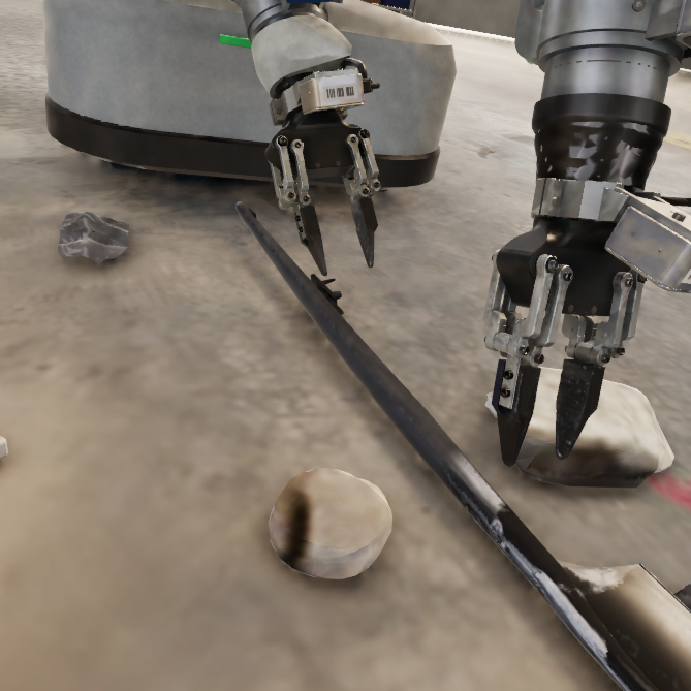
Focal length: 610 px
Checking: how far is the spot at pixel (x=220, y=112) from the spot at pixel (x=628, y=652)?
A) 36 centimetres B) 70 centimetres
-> B) 70 centimetres
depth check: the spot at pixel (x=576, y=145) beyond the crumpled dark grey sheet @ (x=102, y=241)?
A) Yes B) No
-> B) No
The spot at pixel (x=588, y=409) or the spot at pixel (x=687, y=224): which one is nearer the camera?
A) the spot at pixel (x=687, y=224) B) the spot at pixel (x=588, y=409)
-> A) the spot at pixel (x=687, y=224)
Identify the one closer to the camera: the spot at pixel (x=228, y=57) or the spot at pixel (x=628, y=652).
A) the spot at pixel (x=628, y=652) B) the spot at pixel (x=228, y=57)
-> A) the spot at pixel (x=628, y=652)
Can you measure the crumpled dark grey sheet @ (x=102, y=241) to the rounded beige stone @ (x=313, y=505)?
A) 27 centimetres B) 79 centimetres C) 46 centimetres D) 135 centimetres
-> C) 46 centimetres
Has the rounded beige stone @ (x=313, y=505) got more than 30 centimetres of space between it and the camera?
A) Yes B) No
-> A) Yes
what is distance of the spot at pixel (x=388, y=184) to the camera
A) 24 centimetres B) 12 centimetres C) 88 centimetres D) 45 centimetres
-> C) 88 centimetres
